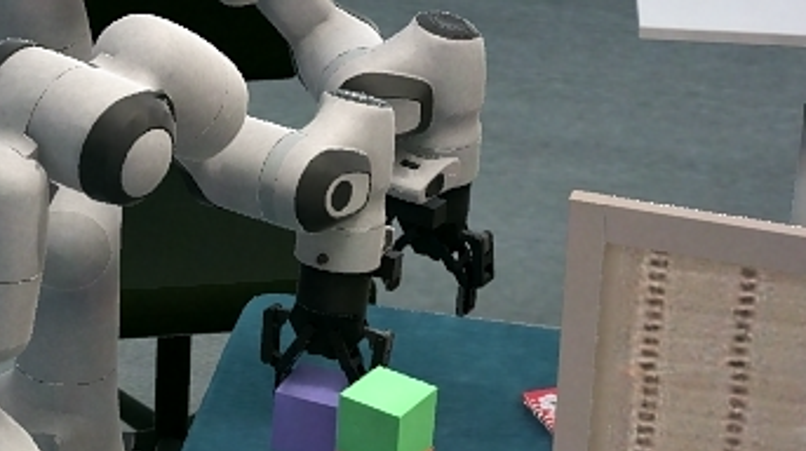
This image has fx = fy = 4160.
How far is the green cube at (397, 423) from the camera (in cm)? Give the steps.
Actual size ≈ 10.6 cm
Edges: (338, 402), (432, 436)
Apparent size = sqrt((432 - 338)^2 + (436 - 402)^2) = 100 px
Distance = focal length * actual size / apparent size = 4160 * 10.6 / 100 = 441.0 cm
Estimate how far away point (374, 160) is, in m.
4.191
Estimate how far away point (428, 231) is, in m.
4.499
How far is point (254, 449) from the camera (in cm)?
457.5
